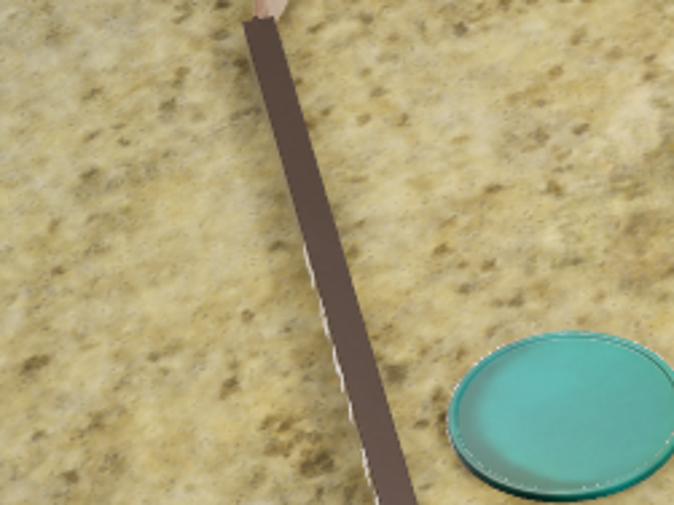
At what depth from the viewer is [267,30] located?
1974 millimetres

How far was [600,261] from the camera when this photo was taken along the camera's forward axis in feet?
6.137

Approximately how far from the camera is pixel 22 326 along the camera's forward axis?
1.872 meters

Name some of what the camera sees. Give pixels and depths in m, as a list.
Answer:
- teal coaster (511,420): 1.800 m

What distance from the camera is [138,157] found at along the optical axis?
1.945 m

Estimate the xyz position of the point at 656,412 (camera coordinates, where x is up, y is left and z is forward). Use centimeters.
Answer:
(-6.1, -12.2, 179.6)

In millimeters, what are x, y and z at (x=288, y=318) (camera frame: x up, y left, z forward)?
(-26, 19, 1862)

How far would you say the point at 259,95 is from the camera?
6.430ft

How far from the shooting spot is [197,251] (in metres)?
1.897

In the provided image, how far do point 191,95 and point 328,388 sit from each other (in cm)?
19.5

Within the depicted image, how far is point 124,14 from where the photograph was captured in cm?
201.8

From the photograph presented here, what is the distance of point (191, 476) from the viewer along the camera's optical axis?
1.798 meters
